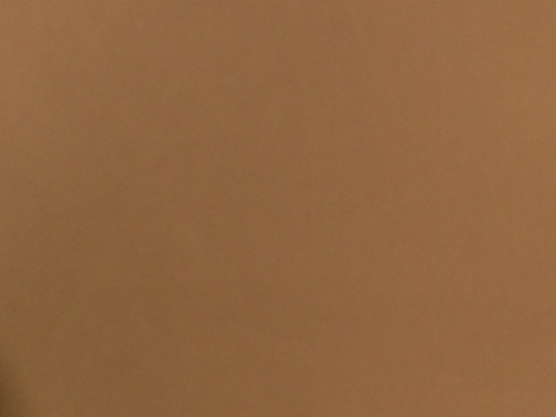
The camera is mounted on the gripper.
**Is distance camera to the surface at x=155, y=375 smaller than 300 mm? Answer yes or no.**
Yes

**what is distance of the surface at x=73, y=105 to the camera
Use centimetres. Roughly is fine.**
About 19 cm.

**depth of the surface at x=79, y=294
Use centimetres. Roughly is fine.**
Looks like 20 cm.

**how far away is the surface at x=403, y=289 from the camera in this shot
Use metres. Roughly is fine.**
Roughly 0.20 m from the viewpoint.

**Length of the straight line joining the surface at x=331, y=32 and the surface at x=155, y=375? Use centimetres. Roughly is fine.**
Roughly 6 cm in a straight line.

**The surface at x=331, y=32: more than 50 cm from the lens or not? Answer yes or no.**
No

